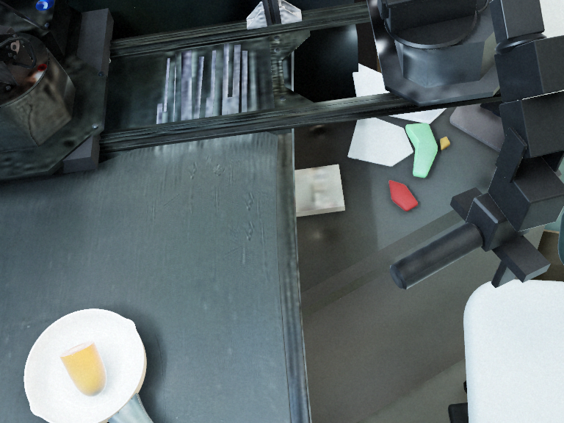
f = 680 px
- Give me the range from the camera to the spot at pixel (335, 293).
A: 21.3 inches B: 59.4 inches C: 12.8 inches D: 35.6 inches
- D: 35.6 inches
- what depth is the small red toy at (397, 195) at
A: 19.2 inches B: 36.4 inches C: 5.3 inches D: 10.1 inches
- B: 36.4 inches
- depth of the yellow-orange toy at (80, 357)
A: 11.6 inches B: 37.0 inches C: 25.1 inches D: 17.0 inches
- C: 25.1 inches
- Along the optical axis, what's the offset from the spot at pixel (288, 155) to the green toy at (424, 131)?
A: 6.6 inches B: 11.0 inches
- A: 6.6 inches
